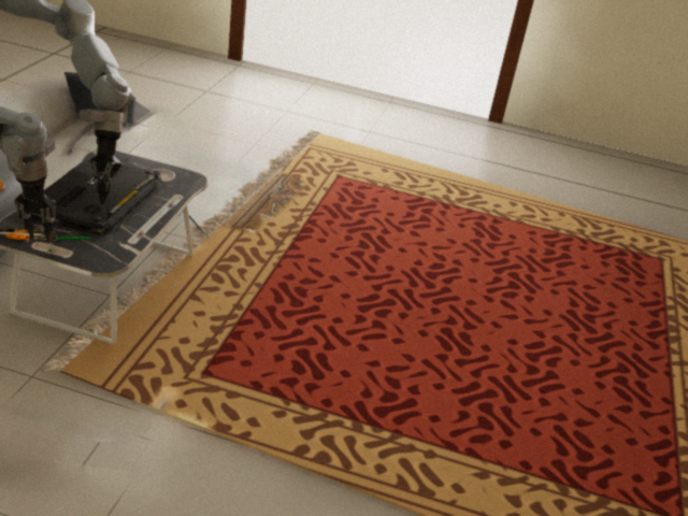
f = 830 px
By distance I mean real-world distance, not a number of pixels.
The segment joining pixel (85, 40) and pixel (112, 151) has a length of 0.34 m.
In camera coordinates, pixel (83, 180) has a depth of 2.44 m.
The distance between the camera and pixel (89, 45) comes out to 2.30 m.
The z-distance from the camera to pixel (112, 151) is 2.25 m.
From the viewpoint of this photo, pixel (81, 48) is 2.32 m away.
